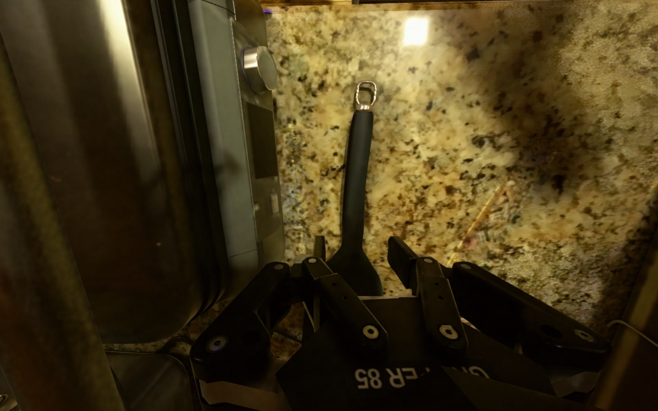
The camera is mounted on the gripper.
[INFO] sensor-to-pixel <149, 142> distance: 124 mm
[INFO] measured depth of the black spatula located at <359, 132>: 216 mm
[INFO] farther one between pixel <201, 253> and pixel <362, 134>: Pixel <362, 134>
[INFO] the black spatula located at <359, 132>–pixel <238, 362> distance: 202 mm
[INFO] pixel <634, 137> z distance from camera: 215 mm
